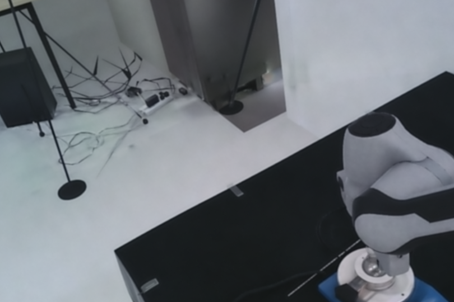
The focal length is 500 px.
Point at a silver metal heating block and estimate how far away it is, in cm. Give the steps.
Location: (380, 289)
Edge pixels: (337, 274), (414, 286)
Size in the image = sqrt((414 - 337)^2 + (286 - 274)^2) = 78 px
Real size: about 14.3 cm
Depth = focal length * real size / size in the image = 500 * 14.3 / 78 = 91.7 cm
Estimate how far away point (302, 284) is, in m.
1.089
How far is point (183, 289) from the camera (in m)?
1.136
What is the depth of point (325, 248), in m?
1.154
